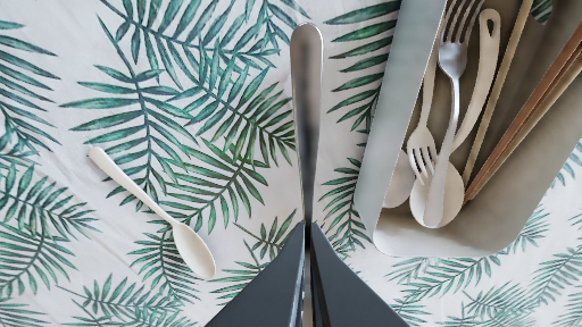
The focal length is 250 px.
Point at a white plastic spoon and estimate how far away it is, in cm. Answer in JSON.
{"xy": [193, 248], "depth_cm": 25.5}
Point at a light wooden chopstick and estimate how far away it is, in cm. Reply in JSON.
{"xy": [480, 134], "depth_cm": 21.9}
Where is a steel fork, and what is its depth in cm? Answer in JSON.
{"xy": [455, 58], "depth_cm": 18.7}
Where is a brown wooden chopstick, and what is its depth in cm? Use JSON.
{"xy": [542, 85], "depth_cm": 16.4}
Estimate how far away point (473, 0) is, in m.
0.171
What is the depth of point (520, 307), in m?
0.353
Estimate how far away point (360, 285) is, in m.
0.062
